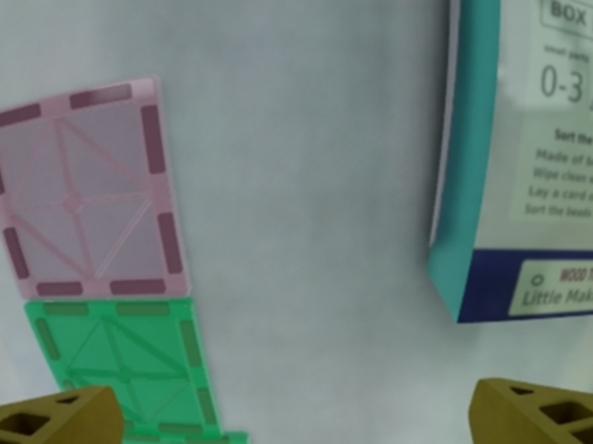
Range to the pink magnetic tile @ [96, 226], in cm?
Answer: 12.3
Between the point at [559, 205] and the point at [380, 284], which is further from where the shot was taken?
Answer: point at [380, 284]
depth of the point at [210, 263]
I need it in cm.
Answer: 13.6
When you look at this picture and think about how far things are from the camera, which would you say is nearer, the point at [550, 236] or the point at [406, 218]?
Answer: point at [550, 236]
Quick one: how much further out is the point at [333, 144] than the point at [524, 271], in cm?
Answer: 2.1
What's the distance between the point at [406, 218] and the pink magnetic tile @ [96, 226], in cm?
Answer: 10.3
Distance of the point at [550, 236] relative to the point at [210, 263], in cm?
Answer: 10.8
